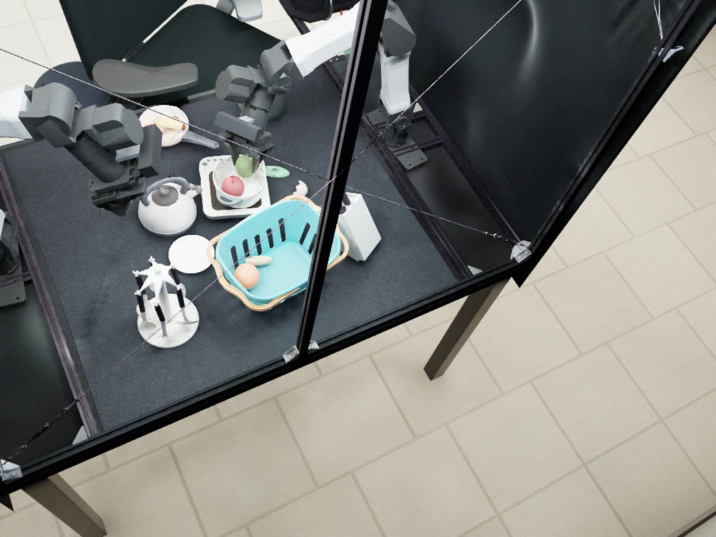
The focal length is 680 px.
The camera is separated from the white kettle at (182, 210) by 1.50 m.
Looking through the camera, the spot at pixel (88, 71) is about 1.94 m away.
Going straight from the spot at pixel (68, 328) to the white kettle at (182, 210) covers 0.34 m.
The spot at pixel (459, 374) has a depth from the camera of 2.30 m.
